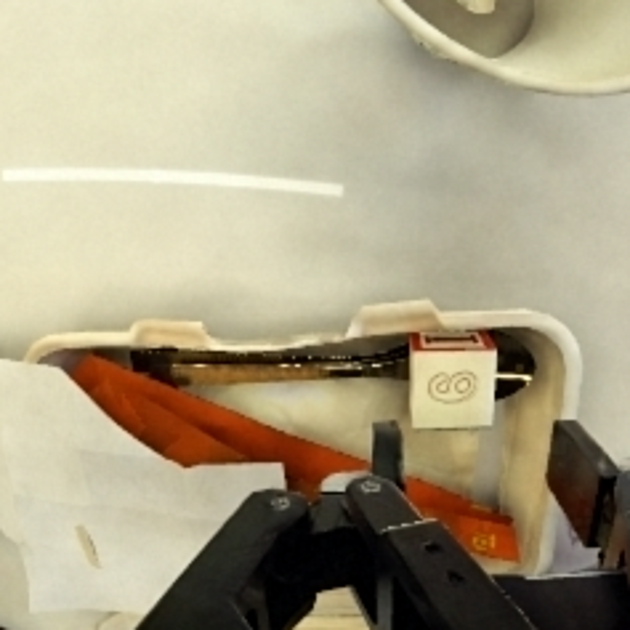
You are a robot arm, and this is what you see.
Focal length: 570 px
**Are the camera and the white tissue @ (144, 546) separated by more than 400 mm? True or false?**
false

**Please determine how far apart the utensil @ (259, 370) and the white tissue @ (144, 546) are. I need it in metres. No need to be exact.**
approx. 0.11 m

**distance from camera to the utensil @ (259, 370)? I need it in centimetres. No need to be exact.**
approx. 23 cm

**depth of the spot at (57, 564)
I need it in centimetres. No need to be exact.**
approx. 26 cm

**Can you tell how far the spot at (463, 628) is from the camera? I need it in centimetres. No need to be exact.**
approx. 7 cm

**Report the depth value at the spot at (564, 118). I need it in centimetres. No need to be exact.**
approx. 20 cm

